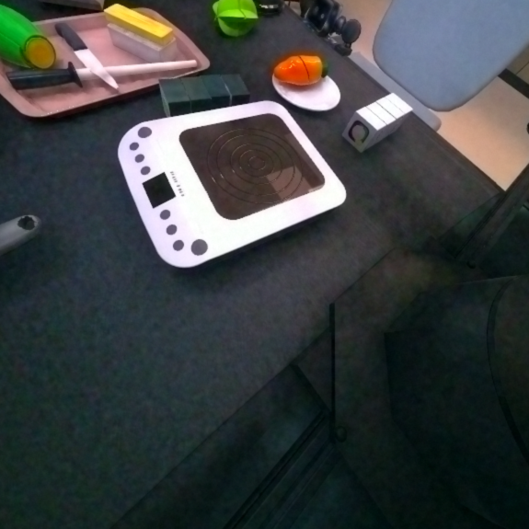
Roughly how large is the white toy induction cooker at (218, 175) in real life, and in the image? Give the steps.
Physical span ≈ 18.1 cm
Edges: (138, 210), (307, 137)
Apparent span = √((307 - 138)² + (210 - 137)²) = 184 px
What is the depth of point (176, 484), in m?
0.15
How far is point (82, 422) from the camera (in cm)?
15.2
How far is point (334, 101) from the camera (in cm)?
33.9
